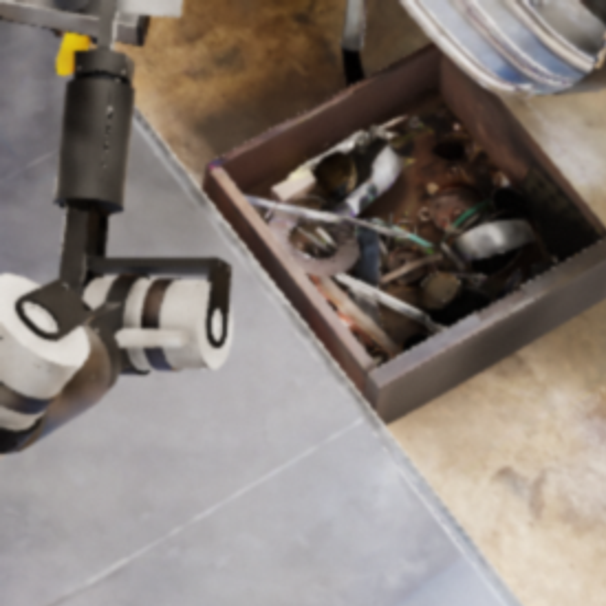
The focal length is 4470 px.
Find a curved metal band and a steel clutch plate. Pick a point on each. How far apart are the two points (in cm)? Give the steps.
Curved metal band: at (494, 232), depth ≈ 451.3 cm
Steel clutch plate: at (344, 254), depth ≈ 451.0 cm
Difference across the image ≈ 15.3 cm
Depth difference = 451.3 - 451.0 = 0.3 cm
Distance = √(difference across the image² + depth difference²) = √(15.3² + 0.3²) = 15.3 cm
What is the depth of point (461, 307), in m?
4.492
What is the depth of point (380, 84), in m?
4.550
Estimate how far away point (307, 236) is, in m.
4.519
